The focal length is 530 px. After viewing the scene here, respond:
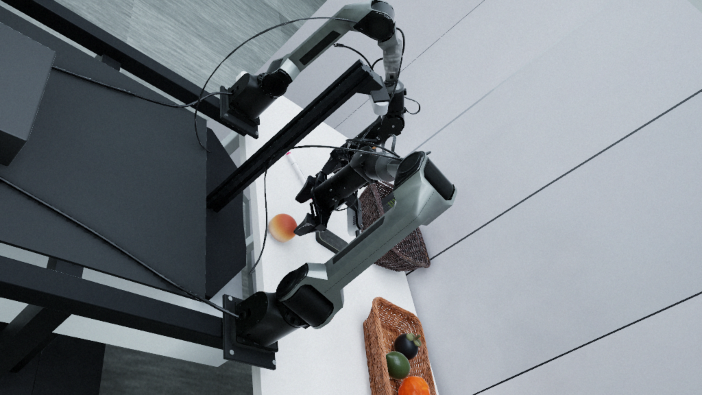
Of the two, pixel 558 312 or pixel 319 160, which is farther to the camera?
pixel 319 160

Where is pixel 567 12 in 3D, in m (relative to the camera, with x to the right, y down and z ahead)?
(0.654, -0.559, 1.589)

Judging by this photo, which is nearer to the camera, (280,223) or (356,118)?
(280,223)

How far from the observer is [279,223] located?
1.228 meters

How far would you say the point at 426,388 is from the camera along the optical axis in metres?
1.226

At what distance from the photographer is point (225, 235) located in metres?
1.107

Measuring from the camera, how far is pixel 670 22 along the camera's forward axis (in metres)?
1.343

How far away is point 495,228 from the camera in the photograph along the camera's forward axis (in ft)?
4.829

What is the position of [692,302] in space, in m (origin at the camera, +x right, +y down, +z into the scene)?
(0.706, 0.218, 1.091)

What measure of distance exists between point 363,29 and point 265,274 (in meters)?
0.577

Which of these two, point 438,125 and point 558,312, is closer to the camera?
point 558,312

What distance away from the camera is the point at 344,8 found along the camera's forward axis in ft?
3.813

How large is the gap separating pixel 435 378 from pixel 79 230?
3.301 feet

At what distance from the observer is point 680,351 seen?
106.9cm

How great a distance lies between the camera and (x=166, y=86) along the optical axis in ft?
4.031

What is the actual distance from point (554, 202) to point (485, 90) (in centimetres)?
49.3

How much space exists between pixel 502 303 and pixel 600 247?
284mm

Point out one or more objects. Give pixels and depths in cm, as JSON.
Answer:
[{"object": "dark mangosteen", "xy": [406, 341], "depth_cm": 129.1}]
